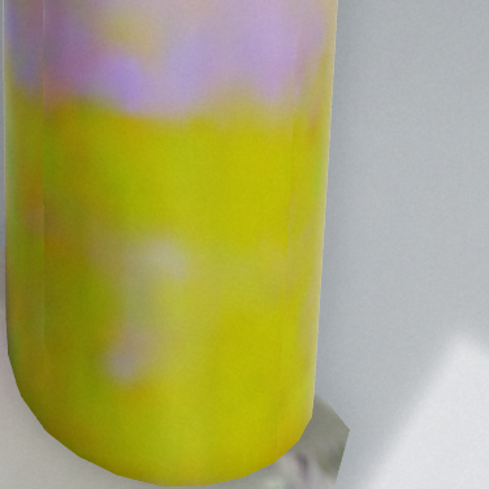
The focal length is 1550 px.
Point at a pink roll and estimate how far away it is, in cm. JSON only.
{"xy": [117, 194], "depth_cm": 13.7}
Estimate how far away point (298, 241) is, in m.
0.14
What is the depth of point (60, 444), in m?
0.15
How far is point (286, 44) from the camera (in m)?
0.14
